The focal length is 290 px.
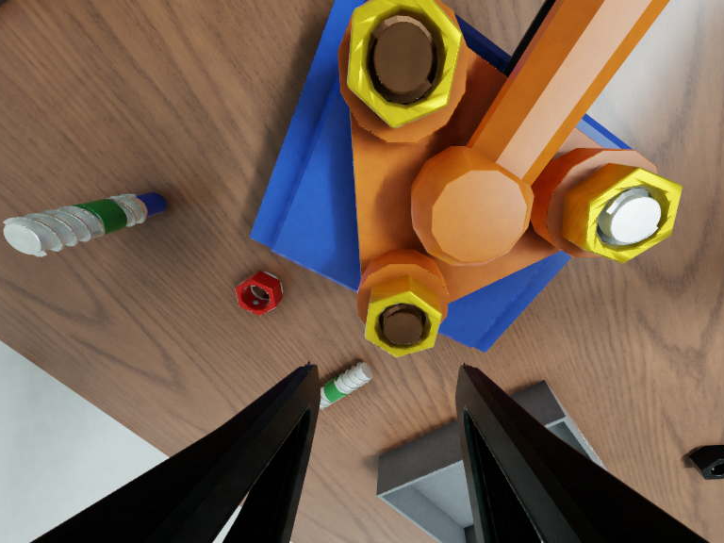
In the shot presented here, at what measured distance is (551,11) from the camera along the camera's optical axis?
0.265 feet

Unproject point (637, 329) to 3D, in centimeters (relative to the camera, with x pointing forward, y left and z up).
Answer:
(22.7, -25.0, -5.3)

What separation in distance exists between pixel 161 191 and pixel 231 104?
8.7cm

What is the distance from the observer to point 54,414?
1.081 ft

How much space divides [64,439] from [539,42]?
0.483m

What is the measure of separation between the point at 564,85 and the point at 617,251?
5.9cm

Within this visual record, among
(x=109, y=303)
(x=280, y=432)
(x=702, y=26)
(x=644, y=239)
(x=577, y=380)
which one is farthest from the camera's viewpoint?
(x=109, y=303)

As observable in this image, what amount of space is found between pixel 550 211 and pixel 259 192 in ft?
0.631

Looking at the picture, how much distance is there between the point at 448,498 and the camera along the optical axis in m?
0.355

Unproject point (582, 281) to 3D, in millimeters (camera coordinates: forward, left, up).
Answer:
(216, -185, -8)

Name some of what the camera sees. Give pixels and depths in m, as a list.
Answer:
- rusty stud [392,321]: 0.114 m
- locknut [275,292]: 0.242 m
- hexagonal nut [424,298]: 0.113 m

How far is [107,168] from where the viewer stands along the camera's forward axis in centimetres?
23.2

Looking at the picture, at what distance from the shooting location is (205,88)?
19.9 cm

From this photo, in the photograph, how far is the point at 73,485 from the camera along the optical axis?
1.035ft

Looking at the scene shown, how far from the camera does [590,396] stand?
0.266 metres

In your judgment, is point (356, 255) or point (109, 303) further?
point (109, 303)

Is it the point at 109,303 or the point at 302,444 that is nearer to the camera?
the point at 302,444

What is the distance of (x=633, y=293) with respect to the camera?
0.214 m
